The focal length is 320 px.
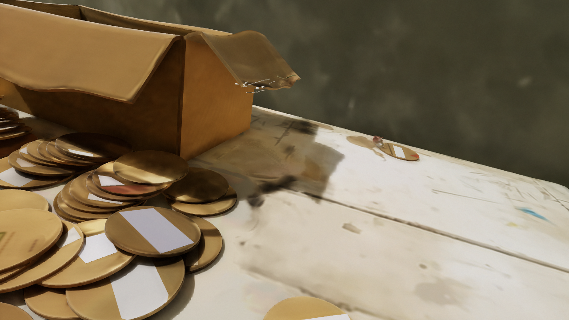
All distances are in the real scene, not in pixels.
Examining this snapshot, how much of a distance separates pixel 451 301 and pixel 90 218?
0.236 metres

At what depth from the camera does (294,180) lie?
1.025 ft

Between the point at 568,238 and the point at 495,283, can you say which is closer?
the point at 495,283

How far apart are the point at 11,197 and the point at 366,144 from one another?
38.2 centimetres

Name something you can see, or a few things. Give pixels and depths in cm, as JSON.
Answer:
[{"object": "disc", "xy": [81, 192], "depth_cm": 21.8}]

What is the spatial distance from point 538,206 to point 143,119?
0.435m

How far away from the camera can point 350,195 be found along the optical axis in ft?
1.007

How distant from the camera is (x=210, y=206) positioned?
0.242 meters

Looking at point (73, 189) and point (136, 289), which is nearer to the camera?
point (136, 289)

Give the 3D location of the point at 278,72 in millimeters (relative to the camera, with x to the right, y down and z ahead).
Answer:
(-6, -88, 322)

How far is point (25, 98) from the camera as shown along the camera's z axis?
1.054 ft

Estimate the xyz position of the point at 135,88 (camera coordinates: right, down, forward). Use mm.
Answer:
(-102, -49, 219)

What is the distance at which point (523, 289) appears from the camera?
0.754 ft

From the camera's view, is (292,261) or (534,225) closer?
(292,261)

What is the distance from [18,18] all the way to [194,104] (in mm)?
154

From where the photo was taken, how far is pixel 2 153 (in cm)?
25.3

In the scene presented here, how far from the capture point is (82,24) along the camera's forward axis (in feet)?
0.837

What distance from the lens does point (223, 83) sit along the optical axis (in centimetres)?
32.1
